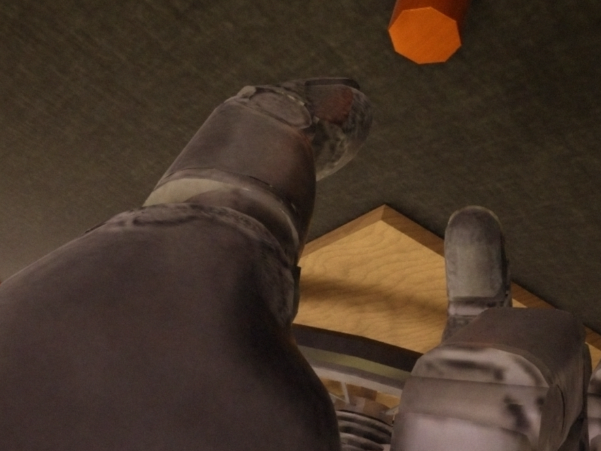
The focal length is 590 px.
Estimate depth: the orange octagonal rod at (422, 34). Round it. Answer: approx. 14 cm
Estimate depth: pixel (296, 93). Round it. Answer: approx. 11 cm
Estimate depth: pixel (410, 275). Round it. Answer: approx. 28 cm
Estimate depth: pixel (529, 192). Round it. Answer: approx. 21 cm
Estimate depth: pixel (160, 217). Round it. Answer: approx. 7 cm
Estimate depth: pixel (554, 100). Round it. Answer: approx. 17 cm
